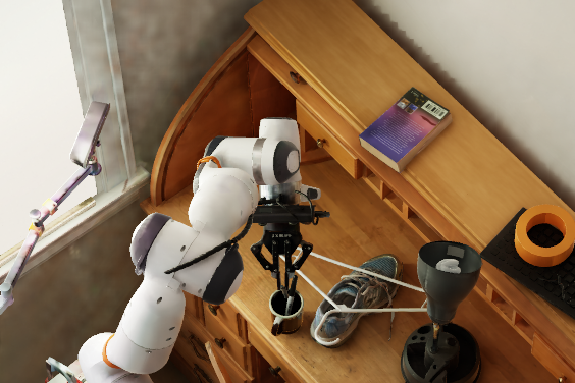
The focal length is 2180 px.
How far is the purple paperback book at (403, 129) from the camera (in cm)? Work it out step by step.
Actual size ~ 17.2 cm
Edges: (376, 157), (433, 100)
Size in the image = sqrt((433 - 376)**2 + (157 - 100)**2) = 81 px
Distance from the camera = focal length * actual size / size in the image = 2180 * 17.2 / 81 = 462.9 cm
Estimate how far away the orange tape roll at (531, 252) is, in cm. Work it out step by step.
Actual size ~ 12.5 cm
Edges: (540, 266), (549, 204)
Size in the image = sqrt((549 - 540)**2 + (266 - 204)**2) = 63 px
Distance from the camera = focal length * actual size / size in the image = 2180 * 12.5 / 63 = 432.5 cm
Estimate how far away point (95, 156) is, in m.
4.696
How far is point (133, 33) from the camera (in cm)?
448.0
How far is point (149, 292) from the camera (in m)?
3.995
